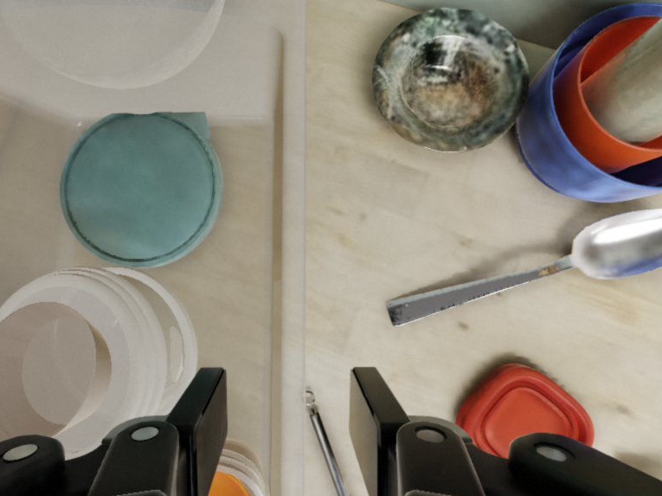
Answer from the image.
How far should the jaws open to grab the teal lid at 160,212? Roughly is fine. Tell me briefly. Answer: Close to 11 centimetres.
The small round marbled dish — how wide is it in reality? Roughly is fine. Tell me briefly. Answer: 10 centimetres, roughly.
how far away is the spoon from the camera in this shot
Roughly is fine. Answer in a sentence. Answer: That's 23 centimetres.
Camera distance of the teal lid at 160,212? Roughly is fine. Answer in a sentence. Answer: It's about 24 centimetres away.
